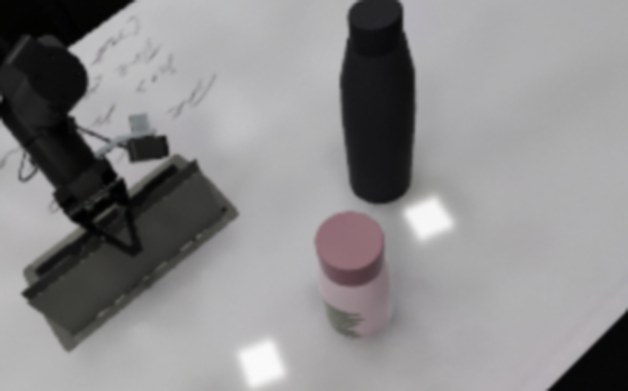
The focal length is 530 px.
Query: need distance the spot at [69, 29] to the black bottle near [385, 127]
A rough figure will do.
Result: They're about 96 centimetres apart.
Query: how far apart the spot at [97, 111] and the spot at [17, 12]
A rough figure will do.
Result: About 90 centimetres, straight-line.
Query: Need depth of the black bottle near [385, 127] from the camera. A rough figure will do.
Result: About 55 centimetres.
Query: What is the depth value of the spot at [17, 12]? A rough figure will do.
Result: Looks like 144 centimetres.
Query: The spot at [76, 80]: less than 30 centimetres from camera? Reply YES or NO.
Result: NO
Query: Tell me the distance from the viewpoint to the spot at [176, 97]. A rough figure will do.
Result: It's about 82 centimetres away.
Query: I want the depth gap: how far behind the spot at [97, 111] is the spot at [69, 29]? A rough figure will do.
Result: by 35 centimetres
